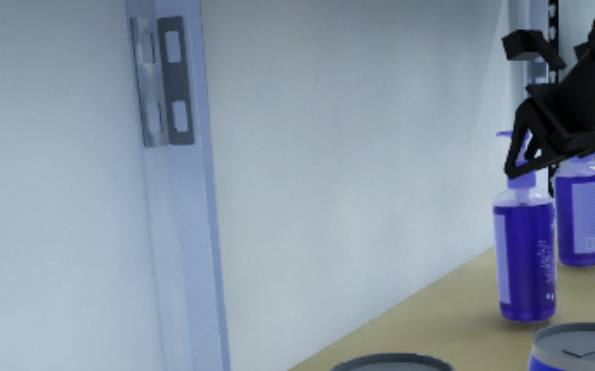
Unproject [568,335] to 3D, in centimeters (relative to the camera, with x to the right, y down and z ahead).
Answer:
(12.8, 7.1, 34.8)

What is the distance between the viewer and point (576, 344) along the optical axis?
1.099 ft

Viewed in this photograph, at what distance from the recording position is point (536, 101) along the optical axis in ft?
2.37

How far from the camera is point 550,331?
350 millimetres

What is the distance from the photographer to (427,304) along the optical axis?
35.31 inches

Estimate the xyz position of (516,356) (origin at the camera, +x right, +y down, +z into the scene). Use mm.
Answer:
(209, 163, 706)

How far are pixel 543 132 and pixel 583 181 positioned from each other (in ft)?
0.96

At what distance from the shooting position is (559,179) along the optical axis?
1.01 metres

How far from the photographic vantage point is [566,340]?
1.118ft

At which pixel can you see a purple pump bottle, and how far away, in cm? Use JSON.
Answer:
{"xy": [590, 193], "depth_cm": 99.2}

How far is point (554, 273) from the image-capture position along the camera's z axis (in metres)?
0.79

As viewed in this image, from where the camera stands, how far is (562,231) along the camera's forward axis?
1.02 metres
